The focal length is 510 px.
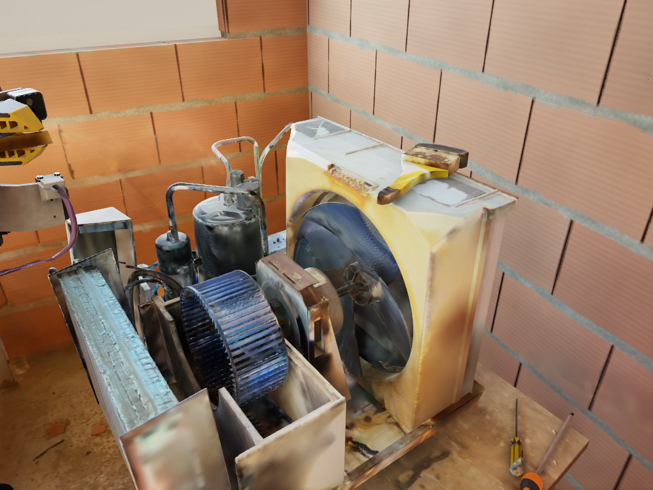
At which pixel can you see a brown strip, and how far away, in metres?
(11, 143), 0.645 metres

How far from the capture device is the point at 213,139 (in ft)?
6.11

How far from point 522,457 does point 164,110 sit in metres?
1.52

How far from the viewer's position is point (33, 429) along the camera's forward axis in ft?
5.31

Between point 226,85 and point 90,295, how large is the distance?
1330 mm

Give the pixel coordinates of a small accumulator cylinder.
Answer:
(183, 272)

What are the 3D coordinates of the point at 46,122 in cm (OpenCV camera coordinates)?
(-87.0, -37.9, 158.9)

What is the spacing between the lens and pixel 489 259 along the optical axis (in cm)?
66.3

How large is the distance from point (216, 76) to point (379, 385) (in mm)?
1352

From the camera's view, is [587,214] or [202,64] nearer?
[587,214]

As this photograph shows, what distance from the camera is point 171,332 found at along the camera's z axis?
2.390 feet

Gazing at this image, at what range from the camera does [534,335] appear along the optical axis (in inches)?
47.18

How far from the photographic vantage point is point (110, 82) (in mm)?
1625

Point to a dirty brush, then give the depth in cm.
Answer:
[418,170], 67.6 cm

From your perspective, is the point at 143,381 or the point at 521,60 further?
the point at 521,60

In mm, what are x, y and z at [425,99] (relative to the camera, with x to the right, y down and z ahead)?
(262, -384, 1350)

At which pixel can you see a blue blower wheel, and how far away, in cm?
(240, 312), 62.9 cm

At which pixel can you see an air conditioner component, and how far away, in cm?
(162, 432), 46.3 cm

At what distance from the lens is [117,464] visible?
1.51m

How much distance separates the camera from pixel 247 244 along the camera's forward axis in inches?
31.44

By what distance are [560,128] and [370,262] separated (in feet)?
1.73
